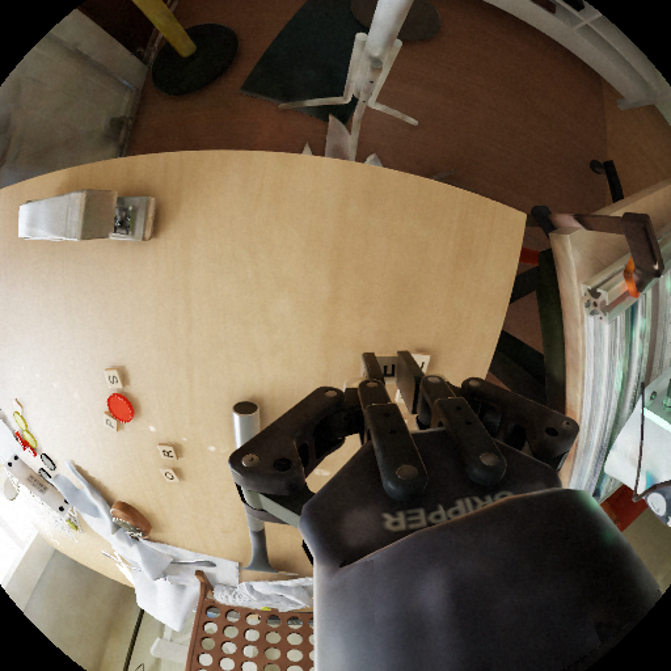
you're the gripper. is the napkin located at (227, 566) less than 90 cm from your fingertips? yes
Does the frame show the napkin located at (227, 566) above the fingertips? no
